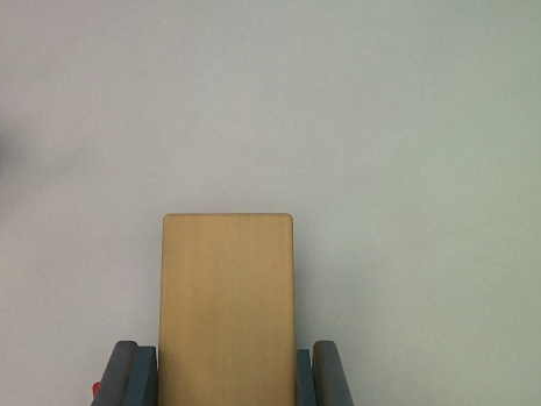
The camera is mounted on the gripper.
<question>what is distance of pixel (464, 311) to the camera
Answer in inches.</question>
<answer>6.7 inches</answer>
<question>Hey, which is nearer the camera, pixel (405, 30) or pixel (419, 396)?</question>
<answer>Pixel (419, 396)</answer>
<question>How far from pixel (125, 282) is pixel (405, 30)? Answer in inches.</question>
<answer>4.0 inches</answer>
